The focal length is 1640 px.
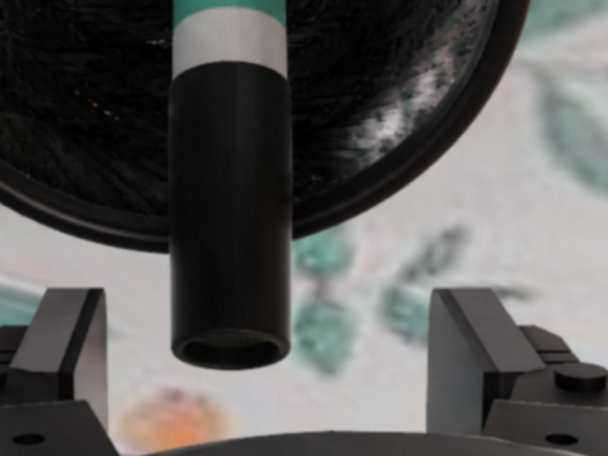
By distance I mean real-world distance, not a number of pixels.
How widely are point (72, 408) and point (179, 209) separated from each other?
3.54 inches

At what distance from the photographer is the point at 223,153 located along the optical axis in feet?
0.721

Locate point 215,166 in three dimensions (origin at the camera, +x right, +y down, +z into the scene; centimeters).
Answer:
(-1.2, -0.8, 21.9)

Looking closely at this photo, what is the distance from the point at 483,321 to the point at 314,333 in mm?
193

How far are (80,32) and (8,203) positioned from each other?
5.1 centimetres

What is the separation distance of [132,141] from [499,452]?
0.191 meters

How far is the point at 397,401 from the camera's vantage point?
386 millimetres

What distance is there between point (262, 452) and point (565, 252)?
30.5cm

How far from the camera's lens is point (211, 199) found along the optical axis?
21.8 centimetres

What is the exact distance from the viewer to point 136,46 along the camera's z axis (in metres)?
0.274

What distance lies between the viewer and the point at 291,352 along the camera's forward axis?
37.6 centimetres

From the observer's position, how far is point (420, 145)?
0.227m

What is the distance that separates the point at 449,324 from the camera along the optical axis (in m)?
0.185

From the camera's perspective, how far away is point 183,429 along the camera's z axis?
1.274ft

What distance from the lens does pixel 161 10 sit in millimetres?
286

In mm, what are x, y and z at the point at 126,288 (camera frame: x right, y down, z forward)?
(-39, 13, 364)

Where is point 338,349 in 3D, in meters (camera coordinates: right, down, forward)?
(0.008, 0.028, 0.376)
